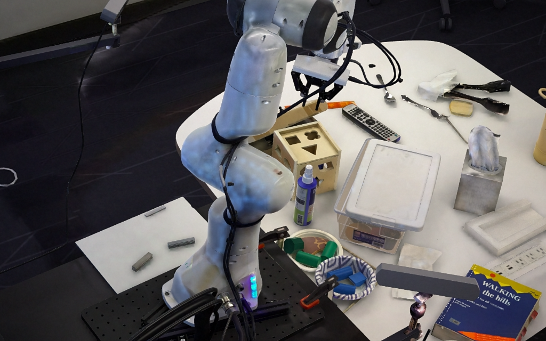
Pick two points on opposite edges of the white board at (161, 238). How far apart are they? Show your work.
True size ≈ 29.9 cm
Edges: (95, 268), (204, 219)
Apparent size = √((204 - 95)² + (268 - 219)²) = 120 px
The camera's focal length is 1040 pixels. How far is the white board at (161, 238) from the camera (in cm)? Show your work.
Depth = focal length × true size / apparent size = 1040 × 29.9 / 120 = 259.1 cm
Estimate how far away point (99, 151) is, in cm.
411.9
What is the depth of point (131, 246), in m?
2.444
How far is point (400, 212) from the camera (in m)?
2.643
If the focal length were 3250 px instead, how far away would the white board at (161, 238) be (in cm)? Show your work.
Depth = focal length × true size / apparent size = 3250 × 29.9 / 120 = 809.8 cm
